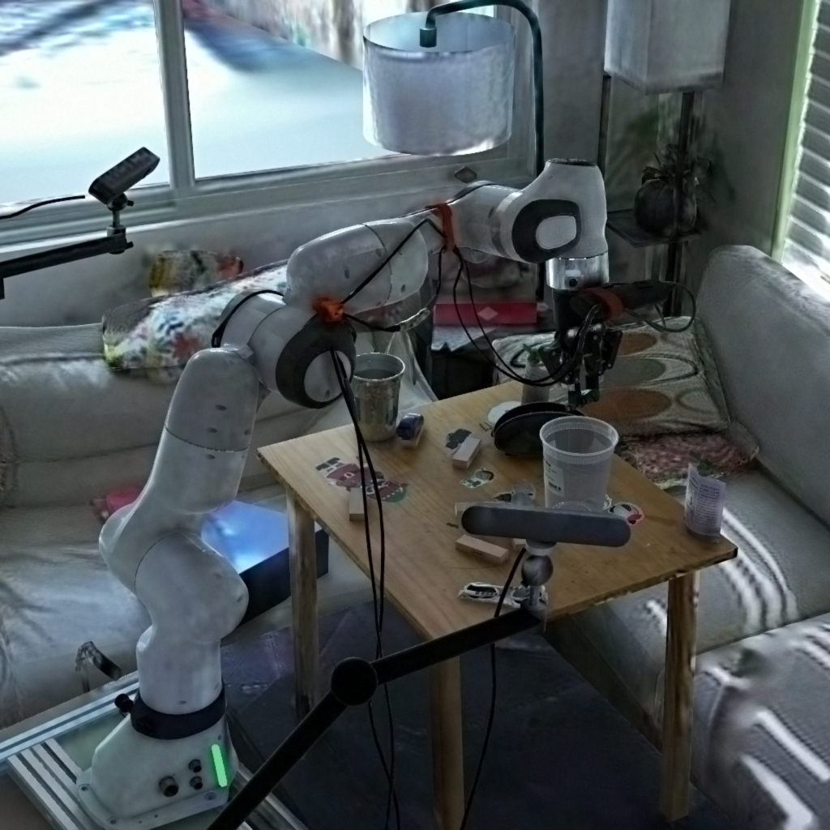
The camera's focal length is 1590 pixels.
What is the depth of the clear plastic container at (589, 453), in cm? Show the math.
True span ≈ 10.0 cm
Edges: (543, 460), (611, 465)
Apparent span = sqrt((611 - 543)^2 + (465 - 460)^2) = 68 px
Depth = focal length * true span / apparent span = 1590 * 10.0 / 68 = 233.8 cm
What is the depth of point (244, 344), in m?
1.992
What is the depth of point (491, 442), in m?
2.613
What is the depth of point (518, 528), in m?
1.651
